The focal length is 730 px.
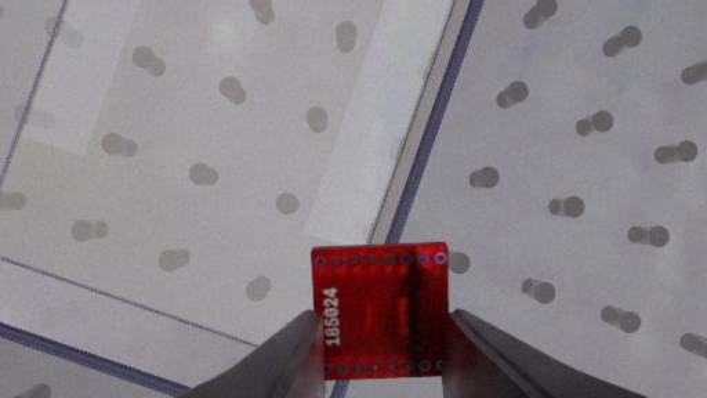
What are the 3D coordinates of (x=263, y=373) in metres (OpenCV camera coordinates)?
(-0.008, 0.015, 0.065)

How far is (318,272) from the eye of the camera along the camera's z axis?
0.105 meters

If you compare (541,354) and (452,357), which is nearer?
(541,354)

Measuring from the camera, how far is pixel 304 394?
74 mm

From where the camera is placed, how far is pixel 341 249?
0.341ft

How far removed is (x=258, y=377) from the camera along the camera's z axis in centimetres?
6.3

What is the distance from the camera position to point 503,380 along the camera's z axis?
2.66 inches

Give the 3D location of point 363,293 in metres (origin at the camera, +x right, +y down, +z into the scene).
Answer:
(0.001, 0.014, 0.106)

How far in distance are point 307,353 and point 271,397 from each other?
0.017 metres

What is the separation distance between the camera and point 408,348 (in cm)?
10.8

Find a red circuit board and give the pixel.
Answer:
(395, 285)

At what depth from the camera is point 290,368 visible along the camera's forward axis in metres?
0.069

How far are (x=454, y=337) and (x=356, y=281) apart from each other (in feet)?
0.059

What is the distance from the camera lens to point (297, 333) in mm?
84

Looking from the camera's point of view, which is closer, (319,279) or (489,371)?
(489,371)

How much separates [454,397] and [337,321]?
21mm

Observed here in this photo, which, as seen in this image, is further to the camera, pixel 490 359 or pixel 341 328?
pixel 341 328
